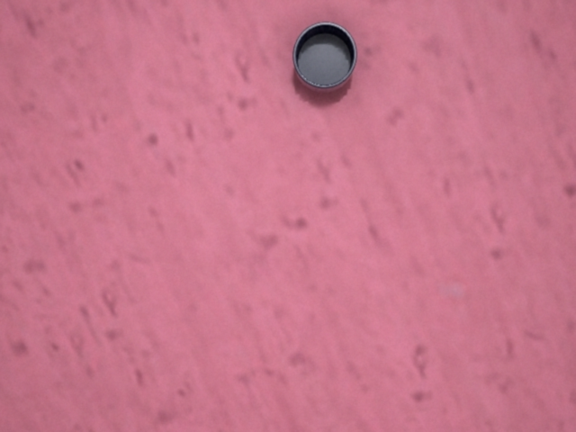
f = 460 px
sensor-to-small dark blue cap @ x=328, y=43 distance:
0.14m
the spot at pixel x=326, y=27 camera distance:
0.13m
depth of the spot at pixel x=309, y=84:
0.13m
